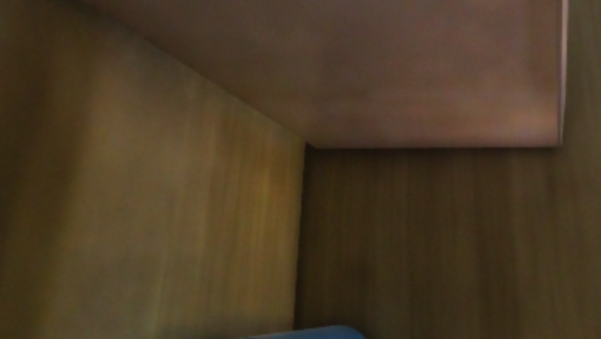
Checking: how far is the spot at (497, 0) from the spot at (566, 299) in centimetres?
about 16.8 centimeters
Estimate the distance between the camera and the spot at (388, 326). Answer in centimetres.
about 26.6 centimeters
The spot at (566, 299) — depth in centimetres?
about 23.0 centimeters
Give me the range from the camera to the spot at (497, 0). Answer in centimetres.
about 12.6 centimeters
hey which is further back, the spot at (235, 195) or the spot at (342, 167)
the spot at (342, 167)
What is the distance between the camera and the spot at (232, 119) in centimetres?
about 24.4 centimeters
